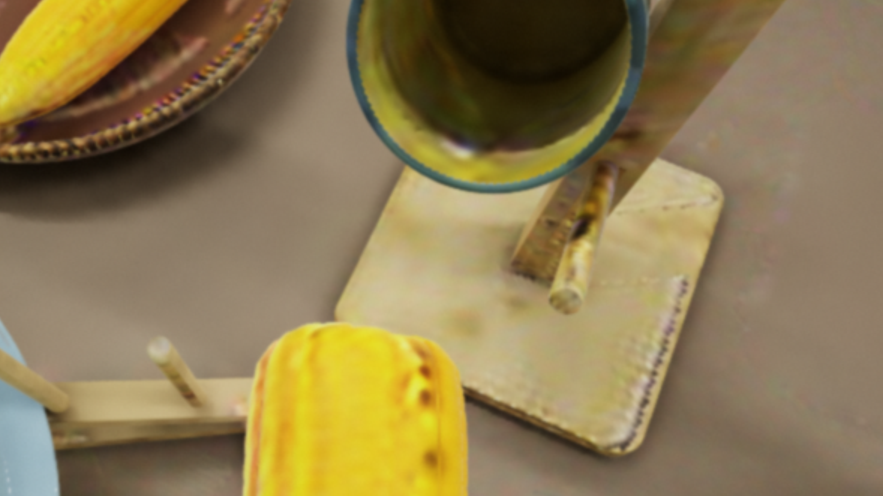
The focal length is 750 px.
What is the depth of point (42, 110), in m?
0.387
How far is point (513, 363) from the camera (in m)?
0.368
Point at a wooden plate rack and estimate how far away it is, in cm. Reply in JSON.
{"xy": [149, 418], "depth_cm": 32.4}
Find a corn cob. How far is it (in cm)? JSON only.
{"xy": [324, 406], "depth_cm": 15.2}
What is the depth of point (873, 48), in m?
0.446
